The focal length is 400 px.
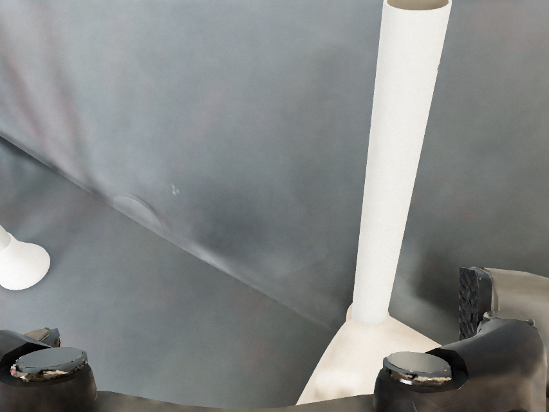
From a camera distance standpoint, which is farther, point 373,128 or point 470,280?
point 373,128

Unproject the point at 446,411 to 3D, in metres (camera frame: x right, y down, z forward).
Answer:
(0.018, 0.022, 0.042)

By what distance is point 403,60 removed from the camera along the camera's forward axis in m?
0.169

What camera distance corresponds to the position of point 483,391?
0.044 m

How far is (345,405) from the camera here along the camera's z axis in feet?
0.167

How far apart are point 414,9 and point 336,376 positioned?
0.770 feet

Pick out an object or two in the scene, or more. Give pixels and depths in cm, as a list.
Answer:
- white leg segment [13,271]: 51.6 cm

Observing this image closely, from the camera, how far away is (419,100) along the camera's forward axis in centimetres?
18.0

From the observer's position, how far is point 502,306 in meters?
0.077

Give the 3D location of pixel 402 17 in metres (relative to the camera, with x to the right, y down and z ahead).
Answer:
(0.051, -0.075, 0.158)

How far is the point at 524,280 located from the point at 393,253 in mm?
174

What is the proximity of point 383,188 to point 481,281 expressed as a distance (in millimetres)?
136

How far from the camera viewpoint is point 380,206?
8.88 inches

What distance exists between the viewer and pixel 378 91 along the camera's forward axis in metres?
0.186

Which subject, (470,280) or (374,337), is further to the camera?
(374,337)

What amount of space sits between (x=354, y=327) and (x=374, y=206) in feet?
0.402

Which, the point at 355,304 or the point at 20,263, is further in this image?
the point at 20,263

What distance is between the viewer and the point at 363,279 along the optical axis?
0.275m
